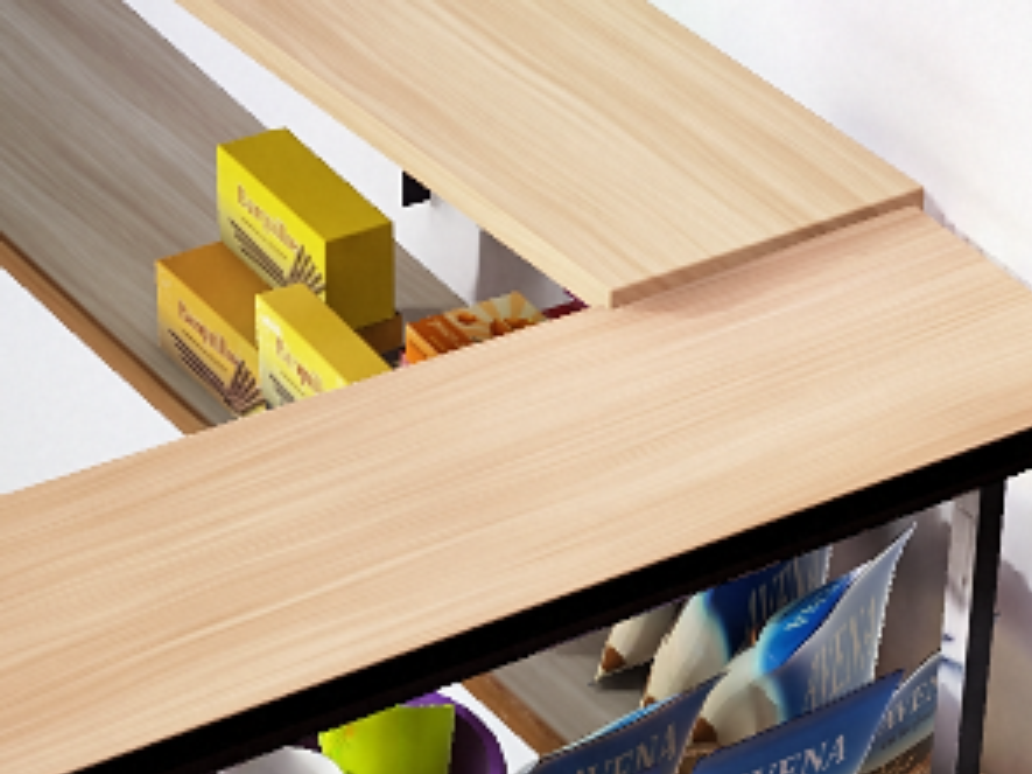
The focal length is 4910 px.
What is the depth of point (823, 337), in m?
3.12
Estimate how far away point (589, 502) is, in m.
2.96
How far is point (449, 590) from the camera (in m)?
2.88
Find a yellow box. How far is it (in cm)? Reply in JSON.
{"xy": [281, 218], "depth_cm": 365.3}
